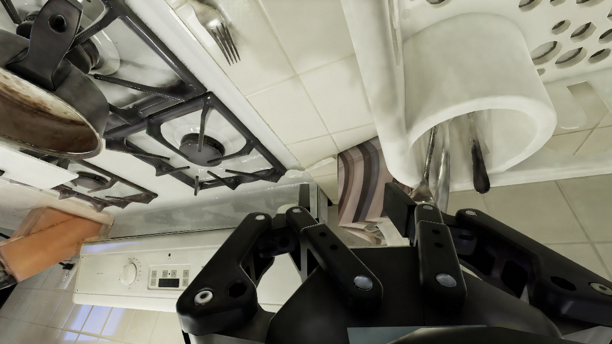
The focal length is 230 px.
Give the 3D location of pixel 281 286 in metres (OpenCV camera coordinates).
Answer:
(-0.042, 0.201, 0.407)

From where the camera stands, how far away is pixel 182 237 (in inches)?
20.97

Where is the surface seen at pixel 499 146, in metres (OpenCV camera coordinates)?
(0.186, -0.025, 0.224)

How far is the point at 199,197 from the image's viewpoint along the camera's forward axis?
63.5cm

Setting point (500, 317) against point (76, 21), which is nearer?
point (500, 317)

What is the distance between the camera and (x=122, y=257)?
612mm

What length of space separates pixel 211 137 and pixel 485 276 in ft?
1.416

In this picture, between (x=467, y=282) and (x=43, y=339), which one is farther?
(x=43, y=339)

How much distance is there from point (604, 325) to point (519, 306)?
0.086 ft

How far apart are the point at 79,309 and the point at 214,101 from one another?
96.4cm

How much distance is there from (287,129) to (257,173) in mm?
178

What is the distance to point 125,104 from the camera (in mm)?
387

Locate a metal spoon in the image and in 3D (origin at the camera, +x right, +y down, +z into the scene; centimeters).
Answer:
(477, 165), at (17.0, -0.7, 23.0)

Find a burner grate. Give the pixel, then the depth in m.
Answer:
(122, 117), 0.331 m

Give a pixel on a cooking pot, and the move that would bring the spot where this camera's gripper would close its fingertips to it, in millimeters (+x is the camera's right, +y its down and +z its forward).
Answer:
(28, 86), offset (-373, -122, 117)

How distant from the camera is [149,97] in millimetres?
334

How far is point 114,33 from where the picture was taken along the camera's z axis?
0.281 m

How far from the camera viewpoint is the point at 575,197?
0.387 m

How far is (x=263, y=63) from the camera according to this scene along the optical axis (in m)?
0.265

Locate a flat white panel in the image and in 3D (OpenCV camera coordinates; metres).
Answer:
[35, 167], at (-0.548, -0.009, 0.470)
